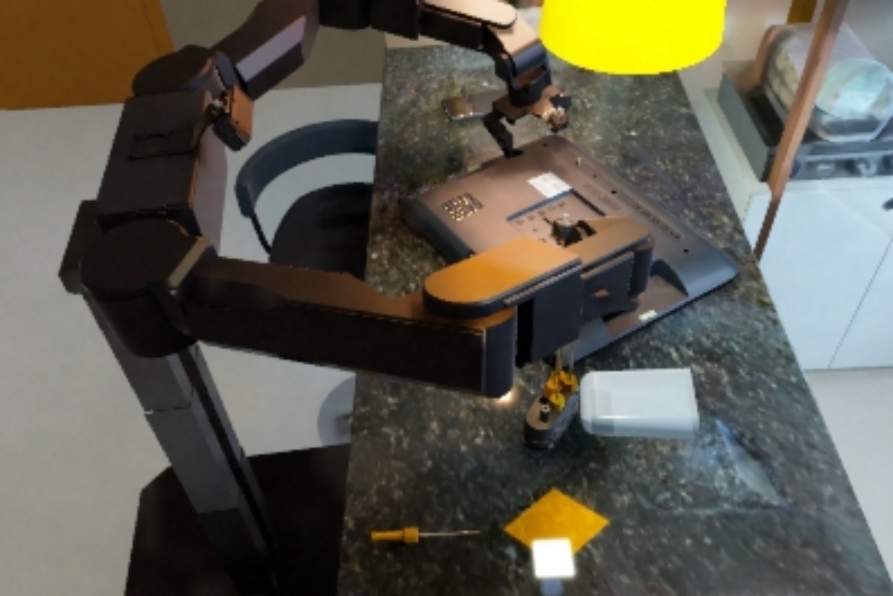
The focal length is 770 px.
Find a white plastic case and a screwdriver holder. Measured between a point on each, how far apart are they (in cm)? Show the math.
White plastic case: pixel (657, 412), depth ≈ 95.8 cm
Screwdriver holder: pixel (536, 439), depth ≈ 96.6 cm
Gap in the image plane ≈ 15.4 cm
Depth gap = 96.6 - 95.8 = 0.8 cm
Straight-line distance = sqrt(gap in the image plane^2 + depth gap^2) = sqrt(15.4^2 + 0.8^2) = 15.4 cm
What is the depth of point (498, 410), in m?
1.026
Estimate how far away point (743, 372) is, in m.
1.043
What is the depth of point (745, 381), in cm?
103.2
